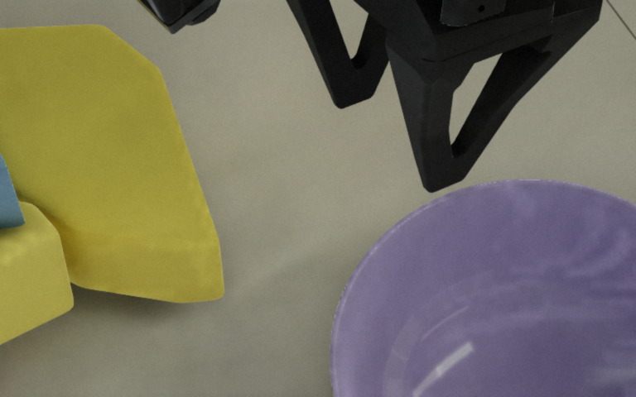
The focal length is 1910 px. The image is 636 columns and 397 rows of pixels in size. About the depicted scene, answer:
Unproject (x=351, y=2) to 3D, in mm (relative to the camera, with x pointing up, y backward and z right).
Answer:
(76, -747, 13)

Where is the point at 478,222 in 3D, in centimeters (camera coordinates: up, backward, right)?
(-0.8, -64.1, 5.4)

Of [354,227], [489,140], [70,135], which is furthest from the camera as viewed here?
[354,227]

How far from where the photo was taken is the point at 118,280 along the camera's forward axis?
25.51 inches

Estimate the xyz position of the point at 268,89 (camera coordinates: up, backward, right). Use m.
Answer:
(0.041, -0.727, -0.019)

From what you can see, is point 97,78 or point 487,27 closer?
point 487,27

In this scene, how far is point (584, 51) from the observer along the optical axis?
2.406 feet

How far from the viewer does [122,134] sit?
64.0 cm

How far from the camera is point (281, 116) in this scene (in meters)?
0.721

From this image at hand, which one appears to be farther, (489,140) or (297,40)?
(297,40)

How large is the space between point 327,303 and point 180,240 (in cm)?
8.1

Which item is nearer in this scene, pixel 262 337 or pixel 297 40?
pixel 262 337

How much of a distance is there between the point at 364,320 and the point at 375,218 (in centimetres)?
7.7

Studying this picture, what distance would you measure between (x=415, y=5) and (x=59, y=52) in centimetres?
17.2

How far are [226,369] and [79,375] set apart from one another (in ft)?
0.168

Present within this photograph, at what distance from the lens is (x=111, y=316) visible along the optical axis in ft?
2.226

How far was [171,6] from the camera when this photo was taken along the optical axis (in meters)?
0.504

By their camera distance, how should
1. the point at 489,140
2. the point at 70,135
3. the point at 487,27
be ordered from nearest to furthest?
the point at 487,27 < the point at 489,140 < the point at 70,135

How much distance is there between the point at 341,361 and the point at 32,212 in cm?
10.9

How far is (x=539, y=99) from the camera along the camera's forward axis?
72.2 cm

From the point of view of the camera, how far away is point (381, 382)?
0.640 metres

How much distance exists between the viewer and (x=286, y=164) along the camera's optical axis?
71.0 cm
